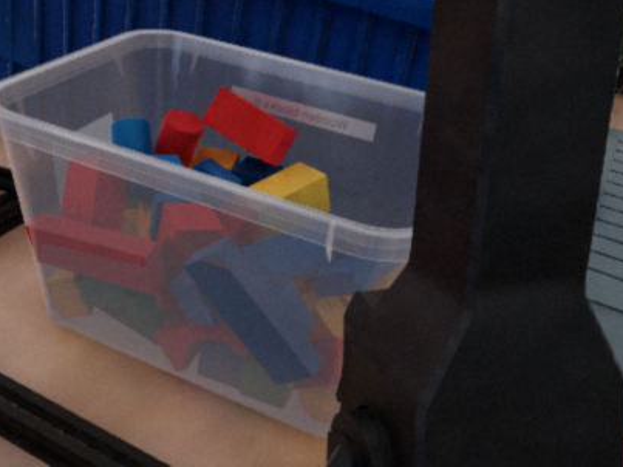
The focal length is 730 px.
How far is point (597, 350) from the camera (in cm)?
20.7
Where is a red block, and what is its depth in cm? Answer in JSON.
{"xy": [232, 121], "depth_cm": 47.8}
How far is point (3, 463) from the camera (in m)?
0.365
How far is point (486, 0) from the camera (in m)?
0.184
